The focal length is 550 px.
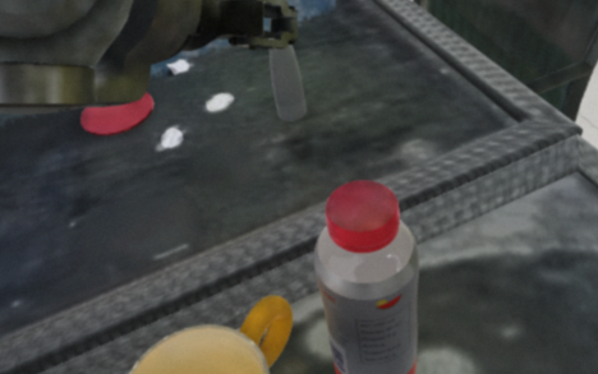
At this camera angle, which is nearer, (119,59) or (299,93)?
(119,59)

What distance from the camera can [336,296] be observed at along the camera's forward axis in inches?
11.91

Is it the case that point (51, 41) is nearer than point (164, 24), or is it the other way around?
point (51, 41)

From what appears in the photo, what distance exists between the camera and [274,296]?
0.391 meters

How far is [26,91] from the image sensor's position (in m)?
0.213

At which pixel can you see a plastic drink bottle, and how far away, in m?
[364, 305], 0.298 m

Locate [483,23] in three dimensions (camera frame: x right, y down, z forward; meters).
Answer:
(0.333, -0.294, 0.991)

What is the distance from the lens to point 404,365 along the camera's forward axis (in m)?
0.360

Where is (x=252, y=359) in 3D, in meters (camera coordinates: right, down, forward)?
(-0.031, 0.114, 0.362)

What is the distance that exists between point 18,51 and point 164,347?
21.6cm

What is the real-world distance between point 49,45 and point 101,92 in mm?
50

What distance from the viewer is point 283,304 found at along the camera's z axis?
1.274ft

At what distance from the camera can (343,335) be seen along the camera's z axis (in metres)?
0.333

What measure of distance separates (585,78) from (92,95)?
73.1 centimetres

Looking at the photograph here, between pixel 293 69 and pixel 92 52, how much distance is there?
38.4 centimetres

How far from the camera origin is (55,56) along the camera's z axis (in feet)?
0.709

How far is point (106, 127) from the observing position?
0.680m

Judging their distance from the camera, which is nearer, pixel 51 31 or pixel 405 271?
pixel 51 31
